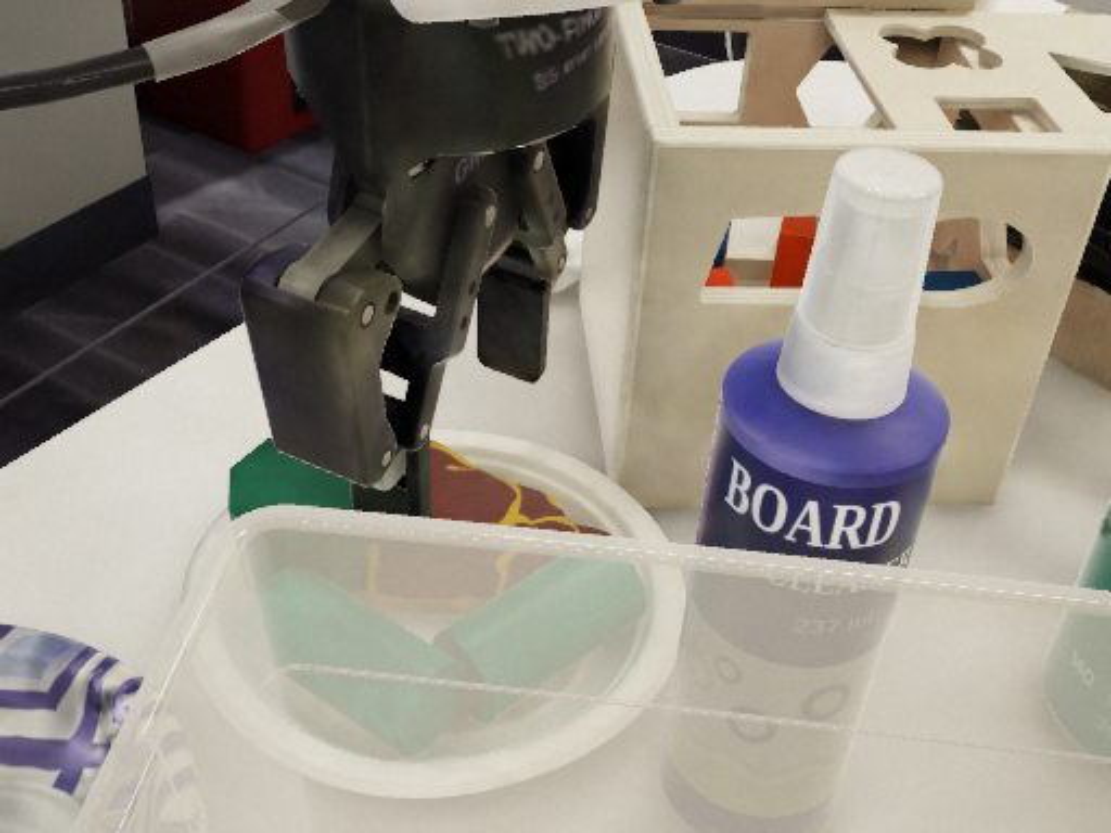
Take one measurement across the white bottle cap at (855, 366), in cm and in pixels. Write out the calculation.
Actual span ≈ 2.7 cm
Endpoints: (781, 353), (908, 376)
Span in pixels = √((908 - 781)² + (376 - 353)²) = 129 px
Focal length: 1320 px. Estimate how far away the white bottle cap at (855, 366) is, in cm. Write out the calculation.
Depth = focal length × actual span / span in pixels = 1320 × 2.7 / 129 = 27.6 cm
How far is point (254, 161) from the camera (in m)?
2.21
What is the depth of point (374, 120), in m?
0.28
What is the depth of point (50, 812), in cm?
35.2
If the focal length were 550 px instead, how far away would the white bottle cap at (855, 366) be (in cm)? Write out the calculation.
Depth = focal length × actual span / span in pixels = 550 × 2.7 / 129 = 11.5 cm
